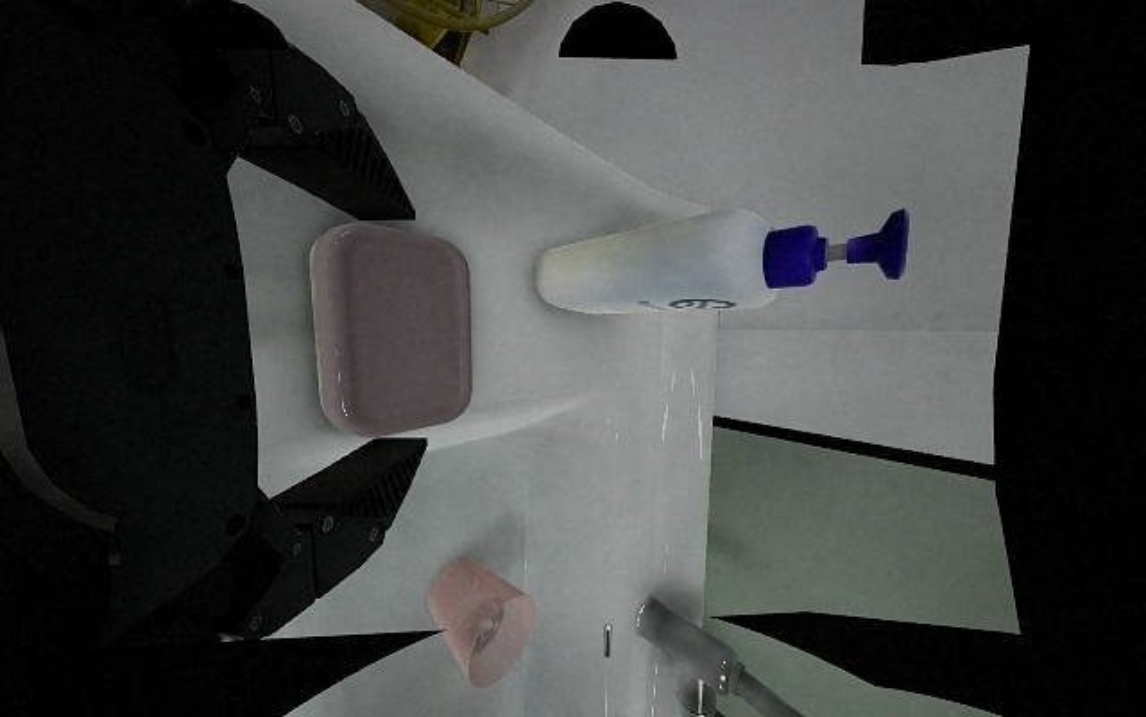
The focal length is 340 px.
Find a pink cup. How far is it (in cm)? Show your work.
Location: (480, 599)
Opposite edges: (429, 593), (521, 654)
Span in the image = √((521 − 429)² + (654 − 593)²) = 110 px
Real span ≈ 11.1 cm
Depth = focal length × real span / span in the image = 340 × 11.1 / 110 = 34.3 cm
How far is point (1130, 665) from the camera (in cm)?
0.9
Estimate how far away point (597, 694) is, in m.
0.40
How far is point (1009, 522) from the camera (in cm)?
1.2
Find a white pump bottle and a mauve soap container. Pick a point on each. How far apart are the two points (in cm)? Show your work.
White pump bottle: pixel (701, 244), depth ≈ 17.3 cm
Mauve soap container: pixel (414, 328), depth ≈ 16.8 cm
Offset across the image ≈ 15.0 cm
Depth offset = 17.3 − 16.8 = 0.5 cm
Total distance = √(offset across the image² + depth offset²) = √(15.0² + 0.5²) = 15.0 cm
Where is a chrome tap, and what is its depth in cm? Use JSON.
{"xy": [701, 658], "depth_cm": 36.3}
